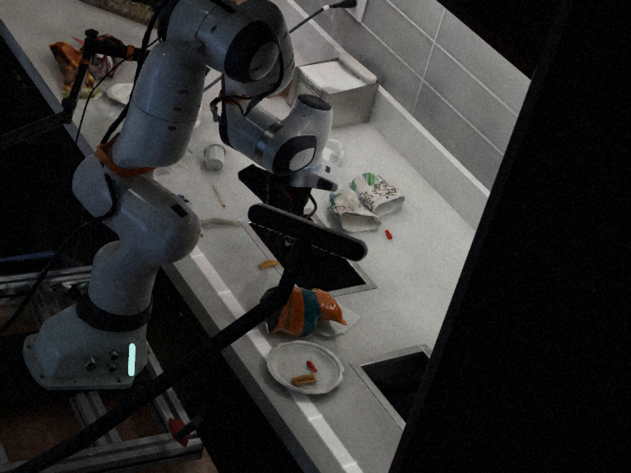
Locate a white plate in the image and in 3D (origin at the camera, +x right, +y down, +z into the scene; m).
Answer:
(290,365), at (-0.047, 0.244, 2.414)

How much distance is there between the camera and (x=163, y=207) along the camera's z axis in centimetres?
207.7

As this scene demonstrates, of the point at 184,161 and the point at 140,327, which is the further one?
the point at 184,161

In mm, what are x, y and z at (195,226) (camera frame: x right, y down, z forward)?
(-196, -17, 2093)

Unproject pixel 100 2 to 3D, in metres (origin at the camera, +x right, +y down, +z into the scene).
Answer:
(-0.570, -0.622, 3.380)

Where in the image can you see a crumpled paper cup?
(345, 203)

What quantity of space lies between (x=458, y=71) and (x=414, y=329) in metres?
0.675

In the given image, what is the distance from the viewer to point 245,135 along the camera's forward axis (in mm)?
2395

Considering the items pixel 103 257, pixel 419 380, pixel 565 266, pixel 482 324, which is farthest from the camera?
pixel 419 380

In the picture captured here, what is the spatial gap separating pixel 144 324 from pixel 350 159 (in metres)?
0.955

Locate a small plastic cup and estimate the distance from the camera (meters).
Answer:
[212, 159], 2.865 meters

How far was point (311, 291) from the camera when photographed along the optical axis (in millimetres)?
2472

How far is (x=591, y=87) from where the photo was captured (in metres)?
1.544

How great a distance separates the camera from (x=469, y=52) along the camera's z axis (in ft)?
9.456

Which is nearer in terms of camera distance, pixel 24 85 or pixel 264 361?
pixel 264 361

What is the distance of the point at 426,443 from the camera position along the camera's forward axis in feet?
6.396

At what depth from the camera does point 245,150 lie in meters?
2.409

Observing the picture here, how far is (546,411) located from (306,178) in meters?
0.920

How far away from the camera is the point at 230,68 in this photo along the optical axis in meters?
2.009

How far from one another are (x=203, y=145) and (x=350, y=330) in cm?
67.2
